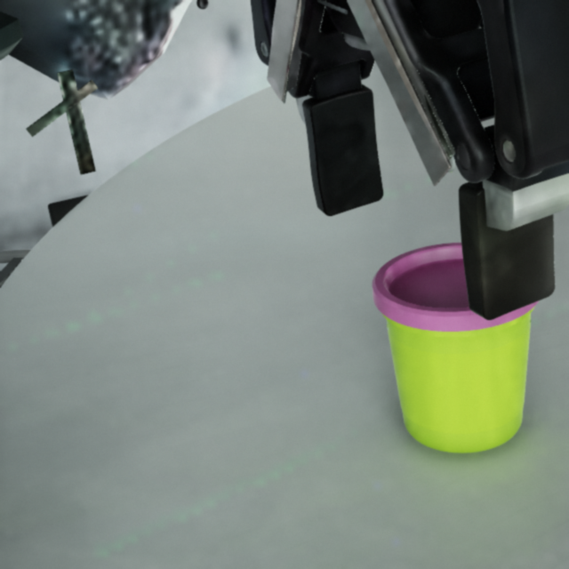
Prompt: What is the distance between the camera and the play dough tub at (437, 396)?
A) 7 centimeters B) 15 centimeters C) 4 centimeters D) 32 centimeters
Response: D

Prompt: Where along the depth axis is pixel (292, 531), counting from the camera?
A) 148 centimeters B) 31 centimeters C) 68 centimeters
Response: B

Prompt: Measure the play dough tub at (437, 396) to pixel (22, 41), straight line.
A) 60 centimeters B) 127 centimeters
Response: B

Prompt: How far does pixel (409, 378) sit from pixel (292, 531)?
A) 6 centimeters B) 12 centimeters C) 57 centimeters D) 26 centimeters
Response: A

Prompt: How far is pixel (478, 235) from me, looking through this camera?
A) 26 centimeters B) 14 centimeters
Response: A

